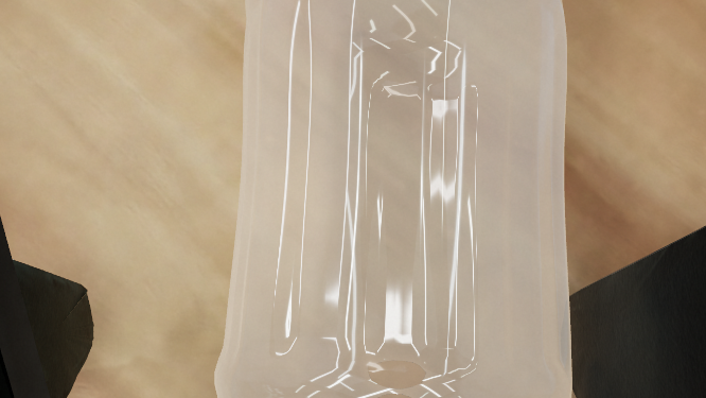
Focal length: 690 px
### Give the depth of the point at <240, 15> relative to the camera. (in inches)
About 7 in from the camera.

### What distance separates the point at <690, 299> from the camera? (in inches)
Its depth is about 3 in.

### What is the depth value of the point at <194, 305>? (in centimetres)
The depth is 16 cm.

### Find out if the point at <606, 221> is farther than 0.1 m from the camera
yes

